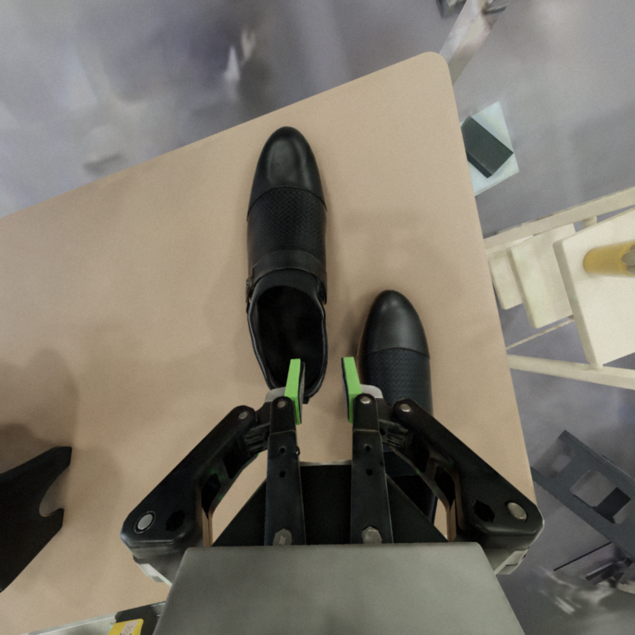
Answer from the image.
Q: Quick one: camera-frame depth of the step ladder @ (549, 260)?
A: ~73.2 cm
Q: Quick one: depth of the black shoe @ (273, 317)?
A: ~25.4 cm
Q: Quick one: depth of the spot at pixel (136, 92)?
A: ~103.4 cm
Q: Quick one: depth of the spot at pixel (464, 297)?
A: ~27.7 cm
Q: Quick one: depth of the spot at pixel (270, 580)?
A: ~3.6 cm
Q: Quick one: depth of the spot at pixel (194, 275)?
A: ~28.1 cm
